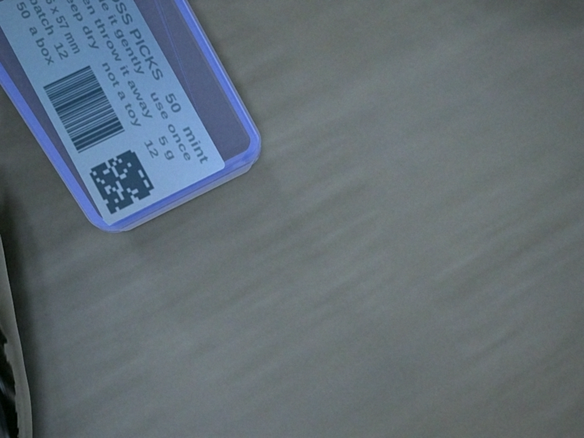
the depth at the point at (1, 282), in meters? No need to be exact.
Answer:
0.23 meters
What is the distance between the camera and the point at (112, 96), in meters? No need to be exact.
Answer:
0.24 meters
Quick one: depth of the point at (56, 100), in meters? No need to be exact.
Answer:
0.23 meters
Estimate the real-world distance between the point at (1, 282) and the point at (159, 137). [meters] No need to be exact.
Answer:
0.05 meters
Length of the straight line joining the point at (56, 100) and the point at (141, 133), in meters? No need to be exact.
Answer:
0.02 meters
